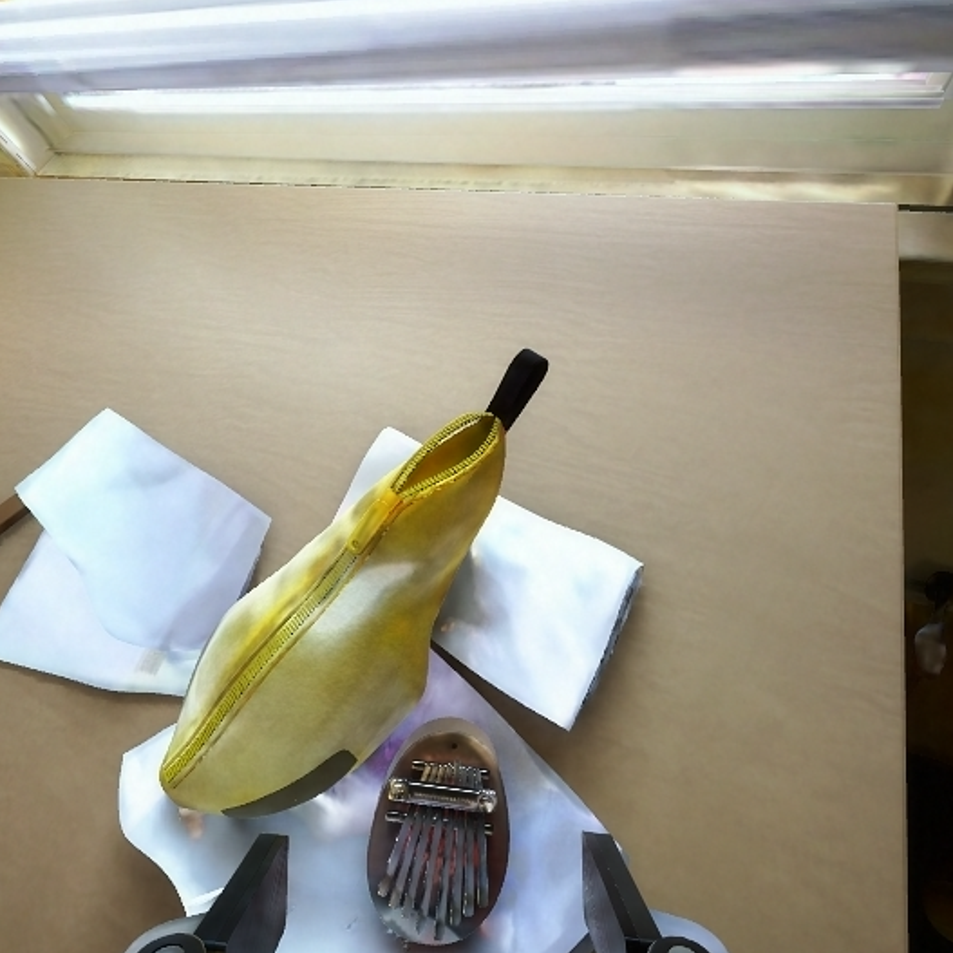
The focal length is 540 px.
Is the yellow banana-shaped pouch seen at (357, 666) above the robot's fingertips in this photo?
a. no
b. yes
b
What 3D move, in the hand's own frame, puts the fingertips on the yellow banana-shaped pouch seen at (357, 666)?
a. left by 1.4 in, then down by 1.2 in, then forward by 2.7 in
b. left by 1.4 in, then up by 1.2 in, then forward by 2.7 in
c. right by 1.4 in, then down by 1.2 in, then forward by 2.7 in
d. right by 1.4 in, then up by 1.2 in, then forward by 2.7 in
b
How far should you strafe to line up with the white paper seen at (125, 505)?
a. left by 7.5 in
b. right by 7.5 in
a
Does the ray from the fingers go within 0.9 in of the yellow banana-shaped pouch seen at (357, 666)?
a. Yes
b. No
b
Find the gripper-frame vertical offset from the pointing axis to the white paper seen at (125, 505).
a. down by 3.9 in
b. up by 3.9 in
b
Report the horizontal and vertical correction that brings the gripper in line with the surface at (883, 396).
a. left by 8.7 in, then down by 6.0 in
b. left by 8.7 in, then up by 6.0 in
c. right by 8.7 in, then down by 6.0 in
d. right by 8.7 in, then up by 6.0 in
d
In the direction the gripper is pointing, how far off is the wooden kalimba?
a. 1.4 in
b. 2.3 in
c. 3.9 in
b
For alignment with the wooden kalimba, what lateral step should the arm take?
Left by 0.4 in
